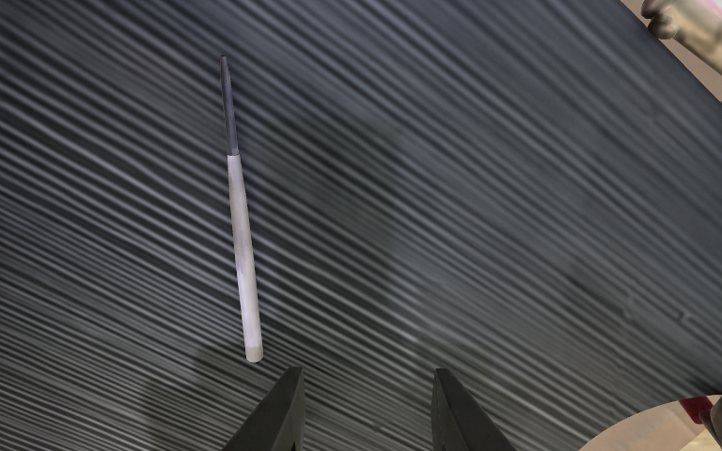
Could you estimate how far the spot at pixel column 566, row 300 is from the camera? No need to be exact.
=> 12 cm
The spot at pixel column 534, row 113 is it farther from camera than the spot at pixel column 155, row 419?
=> no
How far into the scene is the spot at pixel column 142, row 438, counting from the camera? No need to be exact.
=> 14 cm
Say whether the spot at pixel column 566, row 310 is located less than 29 cm from the camera that shot this.
=> yes
What distance separates the spot at pixel column 573, row 416 from the camera? No need to be exact.
=> 14 cm
Depth estimate for the spot at pixel column 398, row 132, please. No need to be exact.
=> 10 cm
